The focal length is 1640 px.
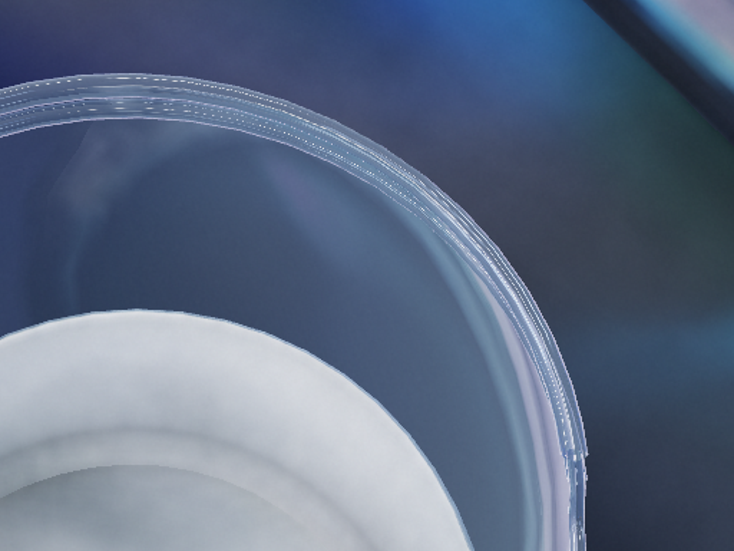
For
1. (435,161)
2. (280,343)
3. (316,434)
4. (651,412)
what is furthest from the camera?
(435,161)

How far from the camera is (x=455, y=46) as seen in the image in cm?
54.7

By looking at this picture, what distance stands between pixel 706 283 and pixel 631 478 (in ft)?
0.24

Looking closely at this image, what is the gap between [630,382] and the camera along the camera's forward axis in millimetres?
495

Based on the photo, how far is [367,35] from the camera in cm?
54.3

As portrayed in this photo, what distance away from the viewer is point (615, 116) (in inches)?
21.44

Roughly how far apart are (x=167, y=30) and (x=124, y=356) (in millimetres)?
156

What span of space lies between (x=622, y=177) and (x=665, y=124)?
0.093 feet

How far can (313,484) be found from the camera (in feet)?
1.45

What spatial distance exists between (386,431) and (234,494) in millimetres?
67

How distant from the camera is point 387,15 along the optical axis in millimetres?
549

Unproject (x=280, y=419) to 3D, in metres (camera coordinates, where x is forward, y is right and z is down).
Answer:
(0.427, -0.023, 0.037)

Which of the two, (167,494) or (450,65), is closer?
(167,494)

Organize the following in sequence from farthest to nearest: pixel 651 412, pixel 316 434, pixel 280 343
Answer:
pixel 651 412
pixel 316 434
pixel 280 343

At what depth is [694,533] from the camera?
0.47 meters

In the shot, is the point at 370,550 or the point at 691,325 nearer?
the point at 370,550

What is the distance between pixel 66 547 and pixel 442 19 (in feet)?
0.74

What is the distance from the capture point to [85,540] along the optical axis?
0.43 metres

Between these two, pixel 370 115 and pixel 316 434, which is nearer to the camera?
pixel 316 434

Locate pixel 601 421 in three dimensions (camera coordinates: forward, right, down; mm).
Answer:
(487, 69, 43)

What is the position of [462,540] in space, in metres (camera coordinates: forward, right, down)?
(0.386, 0.022, 0.062)

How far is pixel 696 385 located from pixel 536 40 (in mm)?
132

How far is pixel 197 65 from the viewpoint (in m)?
0.53
